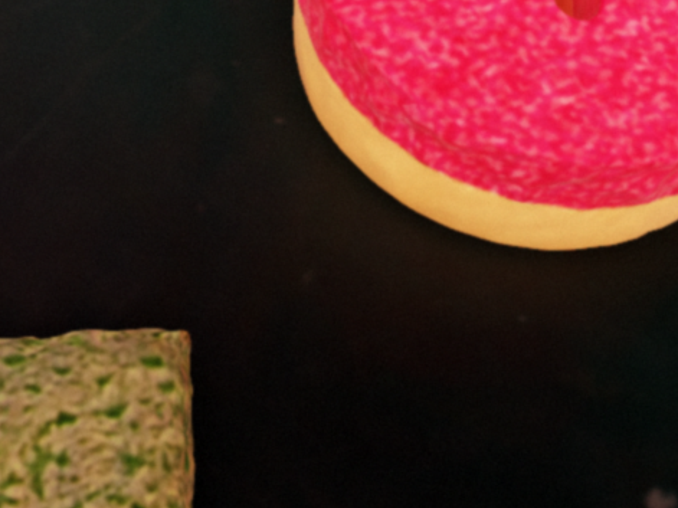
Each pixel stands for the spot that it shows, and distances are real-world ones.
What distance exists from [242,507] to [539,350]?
0.206 feet

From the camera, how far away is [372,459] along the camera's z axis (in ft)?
0.657

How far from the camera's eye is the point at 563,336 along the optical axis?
0.215 metres

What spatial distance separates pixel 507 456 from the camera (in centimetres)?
20.4

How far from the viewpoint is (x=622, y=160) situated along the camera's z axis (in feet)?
0.619

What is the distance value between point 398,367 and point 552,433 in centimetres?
3.0

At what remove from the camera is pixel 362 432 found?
7.96 inches

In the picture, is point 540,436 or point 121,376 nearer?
point 121,376

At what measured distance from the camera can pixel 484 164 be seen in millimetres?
196

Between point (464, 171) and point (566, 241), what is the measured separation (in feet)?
0.098

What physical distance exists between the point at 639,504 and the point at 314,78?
0.326 feet

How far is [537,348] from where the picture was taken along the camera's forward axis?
0.213 m

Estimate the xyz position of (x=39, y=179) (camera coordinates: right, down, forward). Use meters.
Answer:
(-0.057, -0.014, 0.215)

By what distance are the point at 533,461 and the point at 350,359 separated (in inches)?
1.48

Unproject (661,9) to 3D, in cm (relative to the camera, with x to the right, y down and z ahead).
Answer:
(5.7, -4.3, 20.4)

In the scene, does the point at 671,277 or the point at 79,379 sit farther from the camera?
the point at 671,277

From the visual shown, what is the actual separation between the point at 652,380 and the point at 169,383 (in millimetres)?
92

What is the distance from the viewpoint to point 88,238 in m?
0.212

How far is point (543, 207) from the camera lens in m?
0.205

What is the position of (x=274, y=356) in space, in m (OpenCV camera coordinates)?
(-0.012, 0.019, 0.206)
